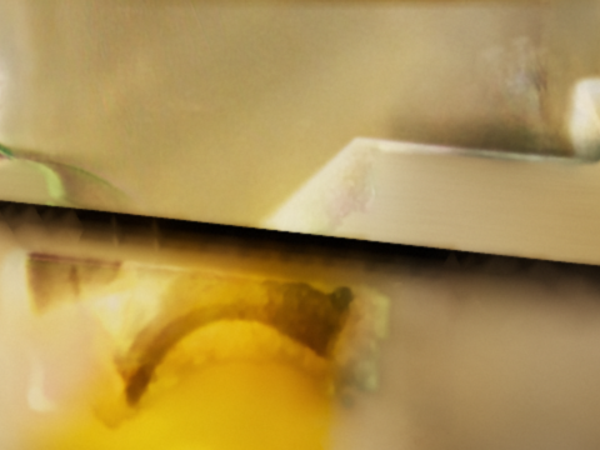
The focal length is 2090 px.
### camera to pixel (344, 83) distance pls
In feet, please. Write numbers in words.
eleven feet

### What is the depth value of pixel (68, 161) in feet? Write numbers in words.
eleven feet

### What depth would a depth sensor at the camera report for pixel (275, 39) in feet? Write numbers in words.
eleven feet

